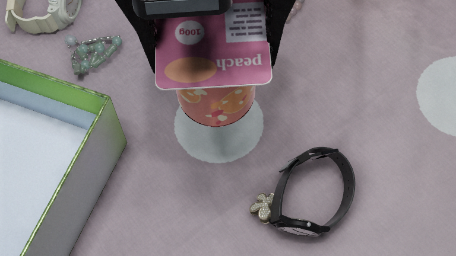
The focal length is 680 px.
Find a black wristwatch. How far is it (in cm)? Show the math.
Position in the image: (277, 217)
Opposite edges: (304, 236), (324, 146)
Size in the image = √((324 - 304)² + (236 - 146)²) = 92 px
Physical size ≈ 6.7 cm
Distance from the camera = focal length × physical size / size in the image = 680 × 6.7 / 92 = 49.5 cm
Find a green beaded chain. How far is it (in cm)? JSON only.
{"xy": [100, 47], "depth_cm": 56.1}
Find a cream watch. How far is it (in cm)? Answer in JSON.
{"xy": [61, 18], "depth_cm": 57.5}
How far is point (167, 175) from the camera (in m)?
0.523
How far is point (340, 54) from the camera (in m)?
0.568
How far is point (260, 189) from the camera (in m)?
0.515
